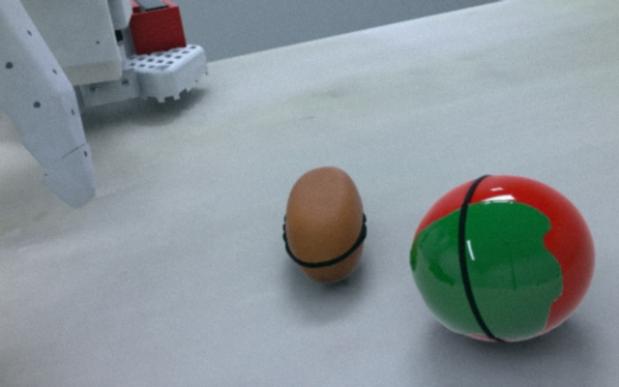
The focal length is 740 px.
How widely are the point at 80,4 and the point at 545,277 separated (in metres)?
0.258

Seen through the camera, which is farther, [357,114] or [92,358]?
[357,114]

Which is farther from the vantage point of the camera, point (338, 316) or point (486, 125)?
point (486, 125)

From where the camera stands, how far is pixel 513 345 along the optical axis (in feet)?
0.557

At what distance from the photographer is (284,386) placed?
0.550ft

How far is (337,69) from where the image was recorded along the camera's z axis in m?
0.433

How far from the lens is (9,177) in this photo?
333 millimetres

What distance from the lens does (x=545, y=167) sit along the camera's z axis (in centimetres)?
26.0

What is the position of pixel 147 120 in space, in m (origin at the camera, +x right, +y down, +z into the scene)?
(-0.085, -0.038, 0.388)

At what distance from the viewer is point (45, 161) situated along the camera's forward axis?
16.8cm

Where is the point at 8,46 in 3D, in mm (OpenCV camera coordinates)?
(-65, -32, 160)

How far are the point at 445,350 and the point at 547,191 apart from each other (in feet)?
0.142

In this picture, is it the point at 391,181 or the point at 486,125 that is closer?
the point at 391,181

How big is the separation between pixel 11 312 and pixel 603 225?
6.87 inches

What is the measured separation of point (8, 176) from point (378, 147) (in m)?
0.167

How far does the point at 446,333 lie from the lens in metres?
0.178

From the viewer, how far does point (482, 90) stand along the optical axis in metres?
0.354

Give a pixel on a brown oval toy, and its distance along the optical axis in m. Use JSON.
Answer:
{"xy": [335, 211], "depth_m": 0.198}
